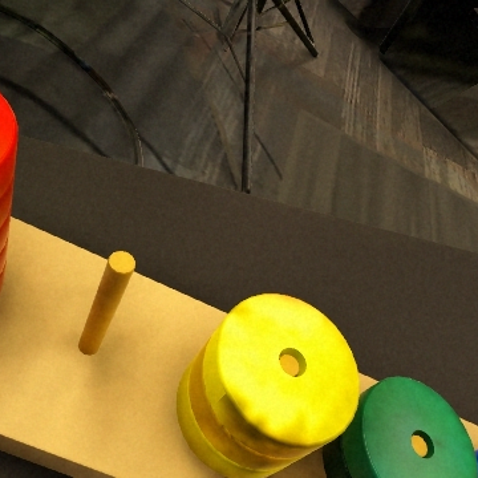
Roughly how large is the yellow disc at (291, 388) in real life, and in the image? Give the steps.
Real span: about 3.5 cm
Edge pixels: (223, 320), (338, 435)
Apparent span = sqrt((338 - 223)^2 + (435 - 320)^2) = 163 px
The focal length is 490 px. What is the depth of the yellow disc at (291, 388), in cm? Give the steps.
Depth = focal length * real span / apparent span = 490 * 3.5 / 163 = 10.5 cm
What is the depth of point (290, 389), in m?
0.107
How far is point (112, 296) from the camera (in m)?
0.103
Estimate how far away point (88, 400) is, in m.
0.118
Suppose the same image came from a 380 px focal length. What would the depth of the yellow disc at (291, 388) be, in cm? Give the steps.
Depth = focal length * real span / apparent span = 380 * 3.5 / 163 = 8.2 cm
